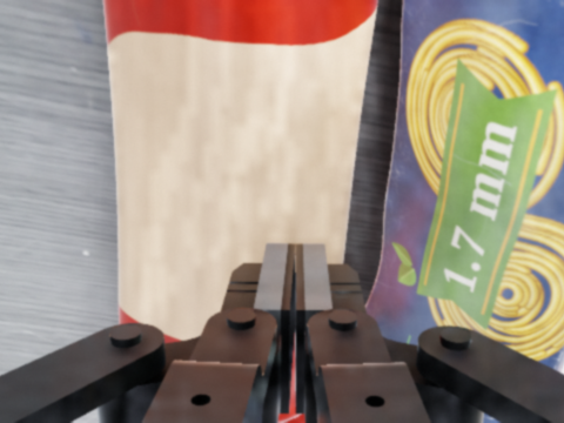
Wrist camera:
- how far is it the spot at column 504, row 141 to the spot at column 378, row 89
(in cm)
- Approximately 5.5 cm.
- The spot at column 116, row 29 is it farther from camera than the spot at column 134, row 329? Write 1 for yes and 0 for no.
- 1
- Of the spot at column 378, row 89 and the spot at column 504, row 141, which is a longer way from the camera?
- The spot at column 378, row 89.
